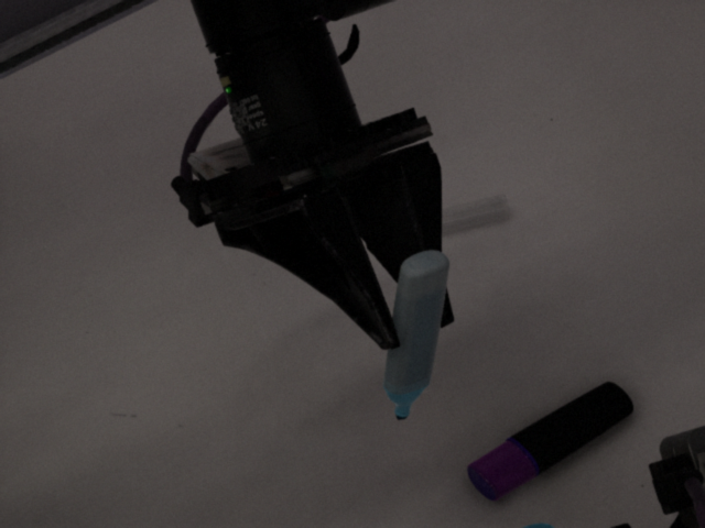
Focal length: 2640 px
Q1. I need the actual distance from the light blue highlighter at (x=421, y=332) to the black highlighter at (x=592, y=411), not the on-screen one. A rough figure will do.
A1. 1 foot

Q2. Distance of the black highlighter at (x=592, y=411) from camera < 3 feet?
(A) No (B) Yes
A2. (A) No

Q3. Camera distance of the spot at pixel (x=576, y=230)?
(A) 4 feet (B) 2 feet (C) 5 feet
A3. (C) 5 feet

